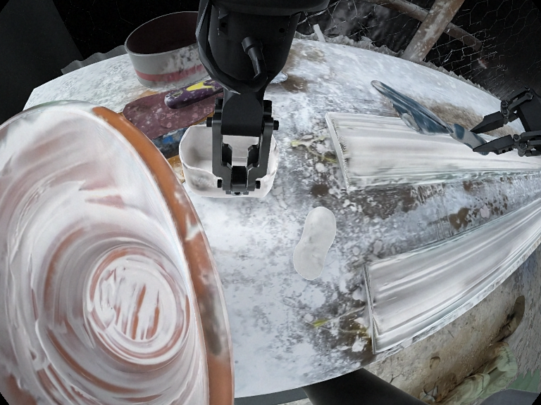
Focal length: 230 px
Question: What's the camera depth reading for the wooden pole at 429,29?
Answer: 38.2 cm.

Question: How far does the white decorative molding at 430,290 lie from the point of view of this shot?
Answer: 24.1 cm.

Question: How far off is the surface at 426,114 from whoever took this picture?
Answer: 17.5 cm.

